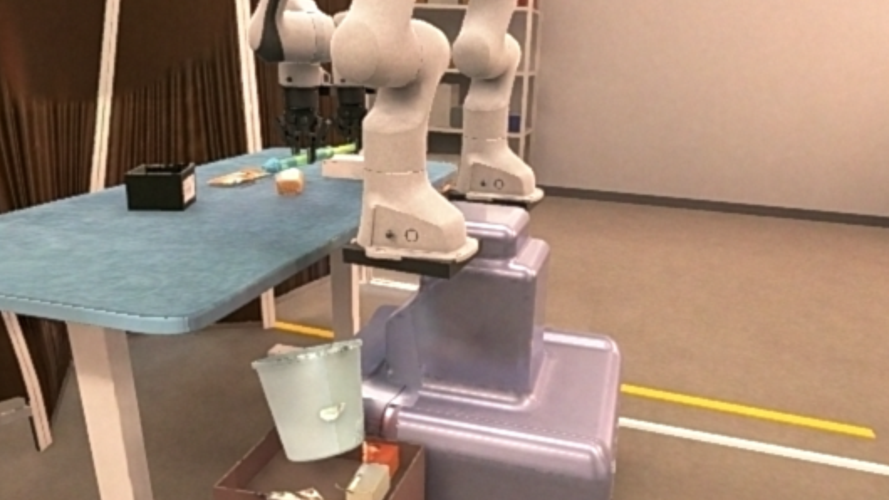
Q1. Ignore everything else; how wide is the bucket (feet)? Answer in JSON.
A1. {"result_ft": 0.5}

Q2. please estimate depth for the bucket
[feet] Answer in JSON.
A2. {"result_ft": 3.6}

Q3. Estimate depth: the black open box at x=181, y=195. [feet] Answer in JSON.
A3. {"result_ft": 4.5}

